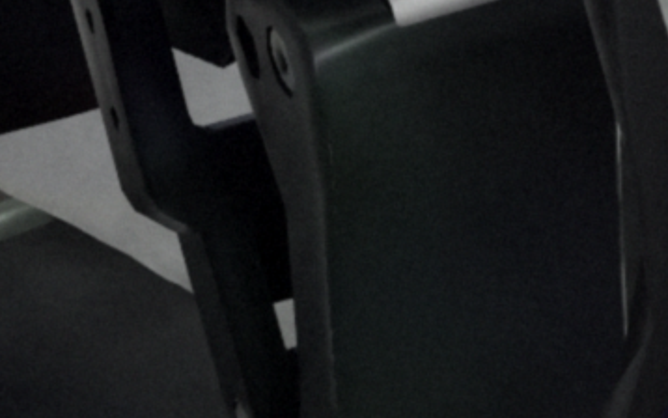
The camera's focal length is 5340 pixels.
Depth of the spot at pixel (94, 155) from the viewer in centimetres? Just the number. 66.5
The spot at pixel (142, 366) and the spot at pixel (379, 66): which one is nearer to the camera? spot at pixel (379, 66)
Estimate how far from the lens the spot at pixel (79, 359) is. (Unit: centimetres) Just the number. 68.1
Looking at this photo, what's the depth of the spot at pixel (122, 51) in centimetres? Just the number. 47.2
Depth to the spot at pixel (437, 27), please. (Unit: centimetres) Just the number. 43.2
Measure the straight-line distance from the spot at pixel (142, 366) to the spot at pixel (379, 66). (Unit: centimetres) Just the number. 26.1
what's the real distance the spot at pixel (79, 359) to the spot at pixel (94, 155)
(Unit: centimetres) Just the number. 3.1
